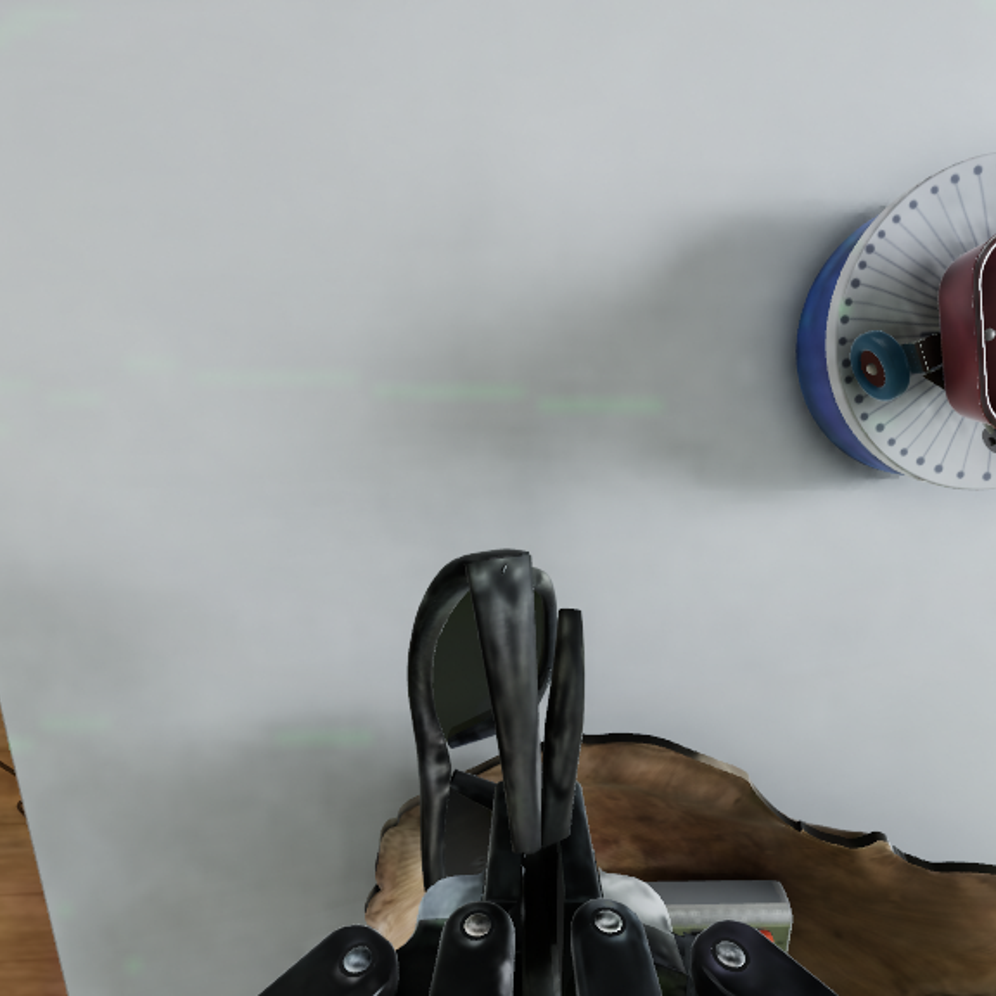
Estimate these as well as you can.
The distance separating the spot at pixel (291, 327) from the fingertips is 177 millimeters.
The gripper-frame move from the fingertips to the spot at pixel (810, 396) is 99 millimeters right, 101 millimeters up and 87 millimeters forward.
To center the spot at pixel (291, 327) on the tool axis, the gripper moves 87 millimeters left and 125 millimeters up.
